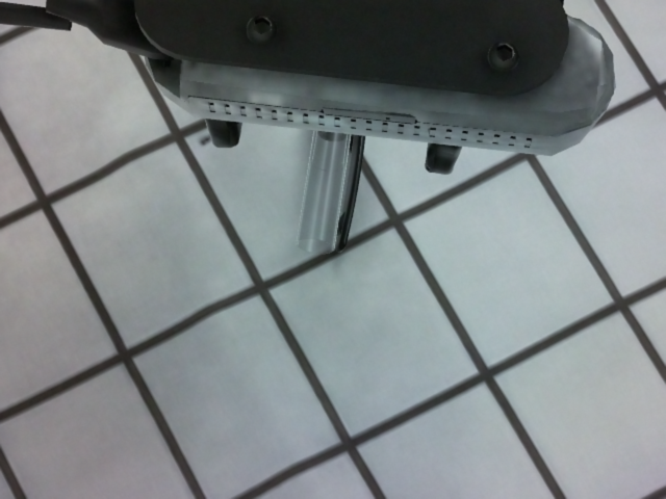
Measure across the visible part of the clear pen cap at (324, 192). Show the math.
Physical size ≈ 1.3 cm
Edge pixels: (305, 189), (356, 197)
Size in the image = sqrt((356 - 305)^2 + (197 - 189)^2) = 52 px
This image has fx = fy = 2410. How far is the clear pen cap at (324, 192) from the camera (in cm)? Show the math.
Depth = focal length * physical size / size in the image = 2410 * 1.3 / 52 = 60.2 cm
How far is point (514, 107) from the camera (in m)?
0.445
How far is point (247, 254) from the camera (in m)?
0.611
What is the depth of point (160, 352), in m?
0.602
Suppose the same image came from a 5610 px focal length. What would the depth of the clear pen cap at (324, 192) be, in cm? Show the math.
Depth = focal length * physical size / size in the image = 5610 * 1.3 / 52 = 140.2 cm
